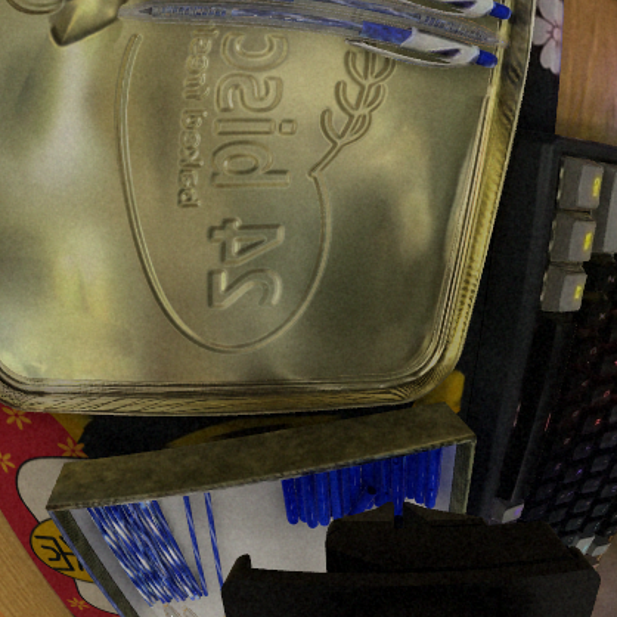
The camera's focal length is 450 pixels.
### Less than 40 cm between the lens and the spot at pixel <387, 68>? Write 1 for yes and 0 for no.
1

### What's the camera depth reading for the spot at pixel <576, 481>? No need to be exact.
23 cm from the camera.

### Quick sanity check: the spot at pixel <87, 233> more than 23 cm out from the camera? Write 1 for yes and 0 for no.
0

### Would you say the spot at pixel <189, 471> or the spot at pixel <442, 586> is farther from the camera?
Farther: the spot at pixel <189, 471>

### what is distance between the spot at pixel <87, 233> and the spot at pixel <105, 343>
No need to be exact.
~5 cm

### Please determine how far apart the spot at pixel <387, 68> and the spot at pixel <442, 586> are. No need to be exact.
Around 17 cm, point to point.

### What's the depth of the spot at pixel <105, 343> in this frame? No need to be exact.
Approximately 17 cm.

